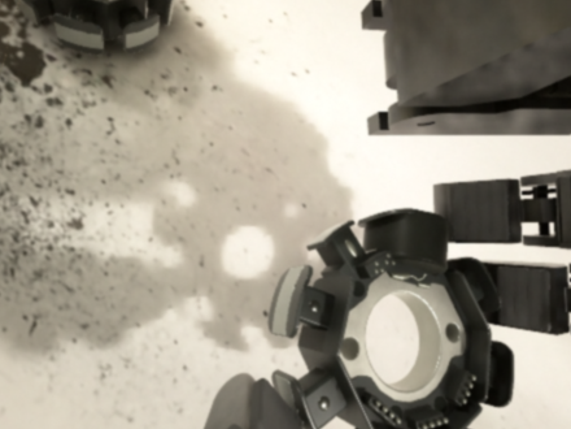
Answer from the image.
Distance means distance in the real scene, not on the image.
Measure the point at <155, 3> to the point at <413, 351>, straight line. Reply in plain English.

It's about 247 millimeters.

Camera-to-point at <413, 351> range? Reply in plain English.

I'd estimate 204 millimeters.

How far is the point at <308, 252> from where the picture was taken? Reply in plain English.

Somewhere near 198 millimeters.

